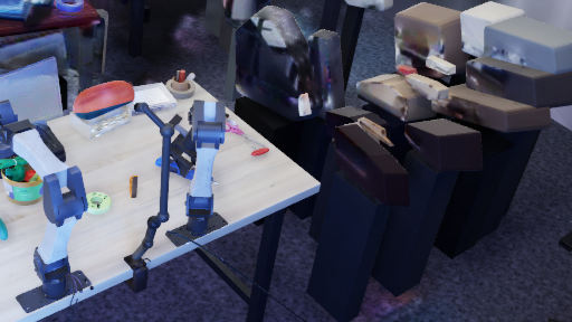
lens-to-clear plastic organizer @ 125,117 distance (m) ... 2.97
d_depth(the pink scissors @ 231,122, the lime green round disc @ 104,207) (m) ... 0.49
point 492,217 range from camera (m) ... 4.06
farthest of point 74,181 and point 434,18 ... point 434,18
less depth (point 3,257 vs point 84,3) ... point 3,257
